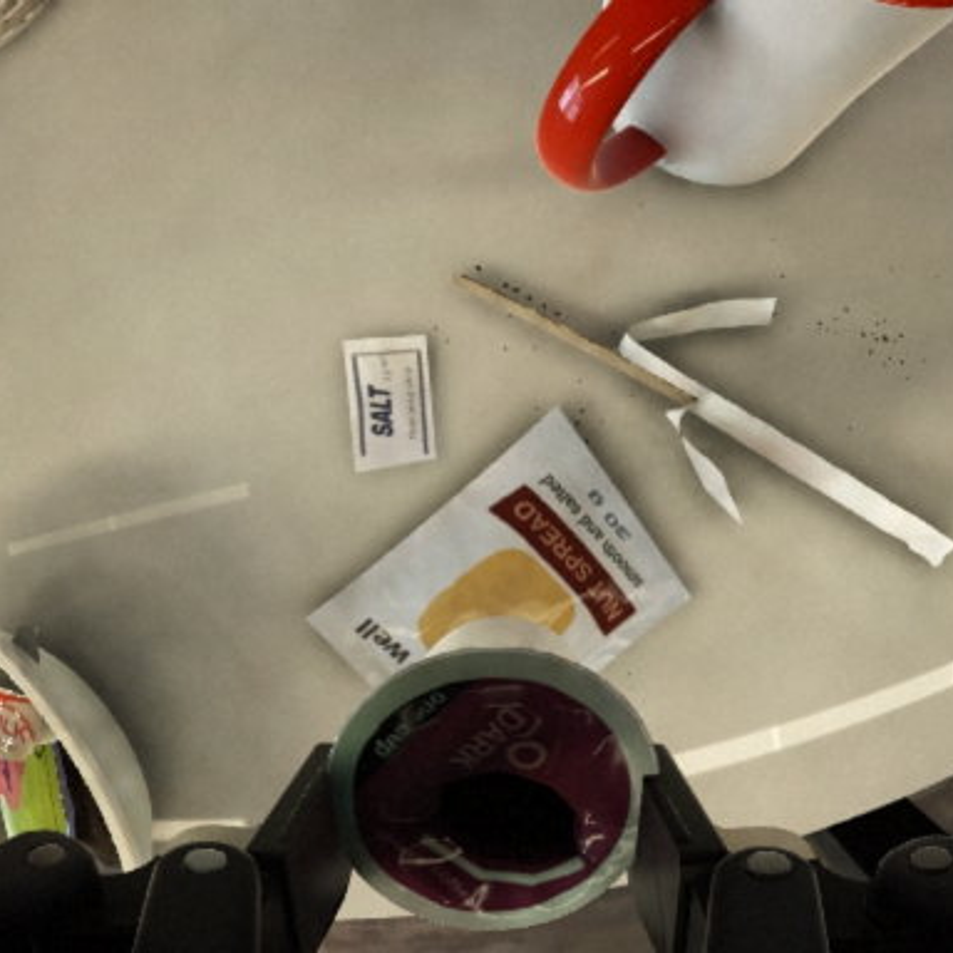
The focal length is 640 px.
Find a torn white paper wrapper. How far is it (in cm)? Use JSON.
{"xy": [805, 467], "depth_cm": 17.3}
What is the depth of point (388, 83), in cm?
19.0
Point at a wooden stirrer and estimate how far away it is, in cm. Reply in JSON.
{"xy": [490, 296], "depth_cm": 18.5}
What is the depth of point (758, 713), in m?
0.188
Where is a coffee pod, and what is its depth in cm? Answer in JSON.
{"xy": [450, 773], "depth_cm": 8.8}
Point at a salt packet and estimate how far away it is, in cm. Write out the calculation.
Pixel: (385, 420)
Edge pixels: (384, 337), (396, 466)
Size in the image = √((396 − 384)² + (466 − 337)²) = 130 px
Actual size ≈ 3.9 cm
Distance from the camera = focal length × actual size ÷ size in the image = 640 × 3.9 ÷ 130 = 19.2 cm
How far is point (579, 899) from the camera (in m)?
0.086
